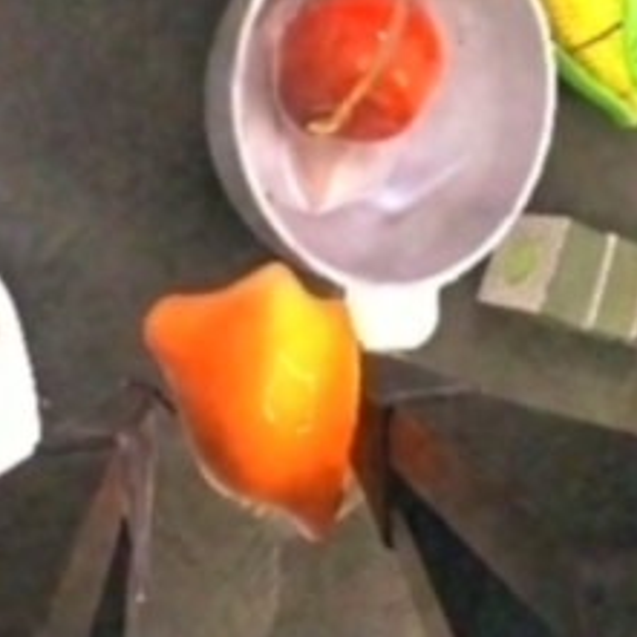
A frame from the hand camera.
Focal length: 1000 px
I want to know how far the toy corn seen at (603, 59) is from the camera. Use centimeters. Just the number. 37.9
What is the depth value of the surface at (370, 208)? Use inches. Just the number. 14.4
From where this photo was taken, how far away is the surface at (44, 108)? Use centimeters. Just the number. 31.1
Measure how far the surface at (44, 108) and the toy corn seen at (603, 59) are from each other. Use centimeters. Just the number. 20.4
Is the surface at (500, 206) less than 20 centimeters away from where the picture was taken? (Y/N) N
